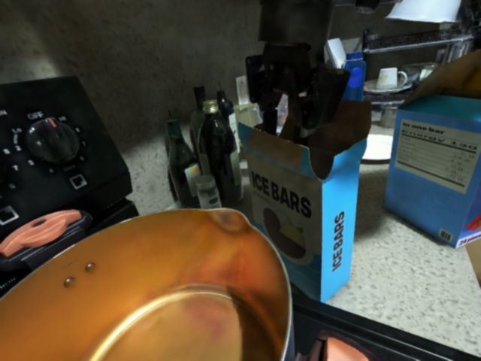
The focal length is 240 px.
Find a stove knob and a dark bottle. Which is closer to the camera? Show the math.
Stove knob: at (41, 135), depth ≈ 26.2 cm
Dark bottle: at (180, 156), depth ≈ 55.7 cm
Comparison: 26.2 < 55.7
Closer: stove knob
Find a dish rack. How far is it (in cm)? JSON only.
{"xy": [444, 39], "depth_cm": 108.4}
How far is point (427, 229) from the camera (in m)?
0.43
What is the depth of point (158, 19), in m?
0.54
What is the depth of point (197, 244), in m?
0.28
